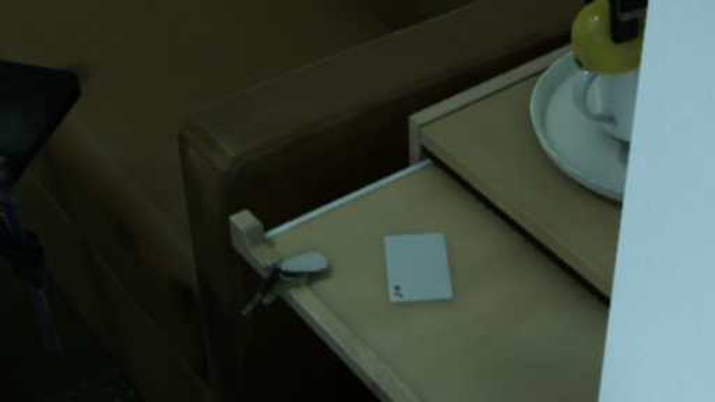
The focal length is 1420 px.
Looking at the white card seen at (408,257) and the spot at (422,9), the camera sits closer to the white card seen at (408,257).
Straight-line distance, the spot at (522,362) to the white card seen at (408,257): 16 cm.
The estimated depth of the spot at (493,221) from the camera is 130 cm.
With the spot at (596,136) set to zero depth, the spot at (67,281) sits at 79 cm.
The spot at (126,256) is at a depth of 176 cm.
The image puts the spot at (522,362) at a depth of 116 cm.
